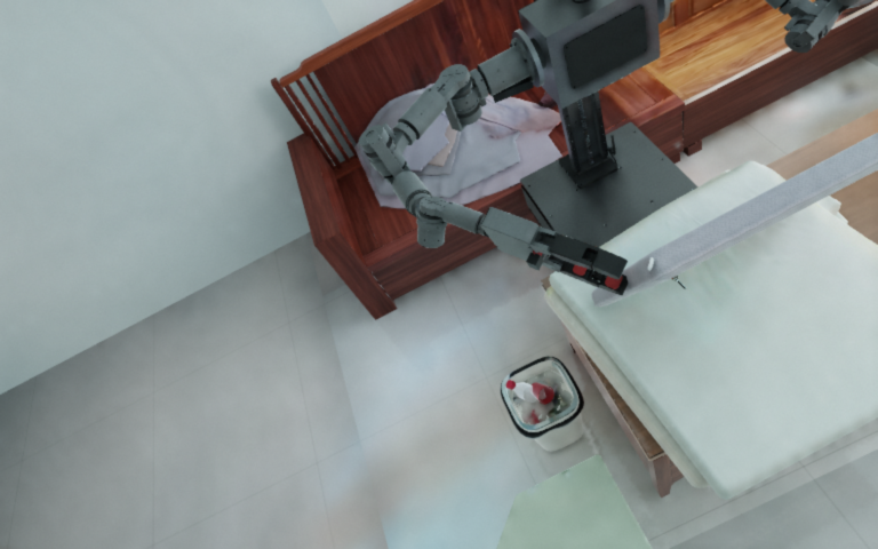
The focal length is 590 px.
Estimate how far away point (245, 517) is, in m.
2.446
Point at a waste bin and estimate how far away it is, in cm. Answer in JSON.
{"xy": [552, 420], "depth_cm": 194.2}
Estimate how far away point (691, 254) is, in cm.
103.7
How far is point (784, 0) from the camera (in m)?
1.558
